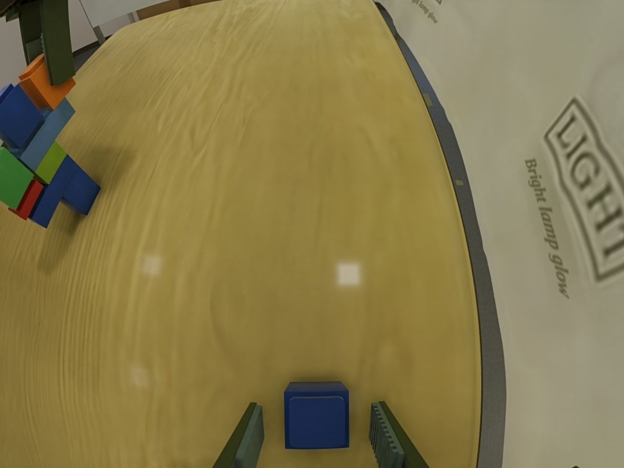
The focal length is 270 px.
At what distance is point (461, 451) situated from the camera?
0.414 ft

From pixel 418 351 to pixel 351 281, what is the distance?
2.63 inches

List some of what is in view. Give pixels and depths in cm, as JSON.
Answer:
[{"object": "dark blue brick", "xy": [317, 419], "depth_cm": 10.7}]

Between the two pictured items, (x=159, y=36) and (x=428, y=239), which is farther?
(x=159, y=36)

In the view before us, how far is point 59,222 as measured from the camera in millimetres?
197

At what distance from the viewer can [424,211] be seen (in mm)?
201

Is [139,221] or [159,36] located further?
[159,36]

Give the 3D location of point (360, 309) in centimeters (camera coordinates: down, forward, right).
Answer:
(4.9, 17.1, 3.2)

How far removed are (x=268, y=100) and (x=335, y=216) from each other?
0.490ft

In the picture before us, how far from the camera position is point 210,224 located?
196 mm

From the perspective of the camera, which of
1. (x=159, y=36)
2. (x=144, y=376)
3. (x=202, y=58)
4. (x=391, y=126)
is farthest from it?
(x=159, y=36)

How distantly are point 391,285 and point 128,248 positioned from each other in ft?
0.678

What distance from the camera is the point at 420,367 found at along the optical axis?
0.155 m

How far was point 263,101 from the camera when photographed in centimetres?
25.2

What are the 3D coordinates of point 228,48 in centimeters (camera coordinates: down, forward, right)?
(-26.0, 30.6, -11.7)

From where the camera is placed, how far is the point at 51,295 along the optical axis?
0.166 metres

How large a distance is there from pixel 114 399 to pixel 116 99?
0.359 metres

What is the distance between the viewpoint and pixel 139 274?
0.586ft
